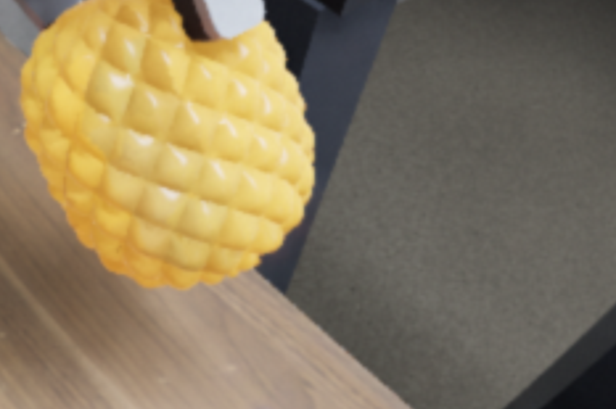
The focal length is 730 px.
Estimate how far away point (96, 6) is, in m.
0.197
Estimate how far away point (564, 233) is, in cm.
173.0
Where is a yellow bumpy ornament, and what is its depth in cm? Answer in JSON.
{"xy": [125, 143], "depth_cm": 18.8}
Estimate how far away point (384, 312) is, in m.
1.471
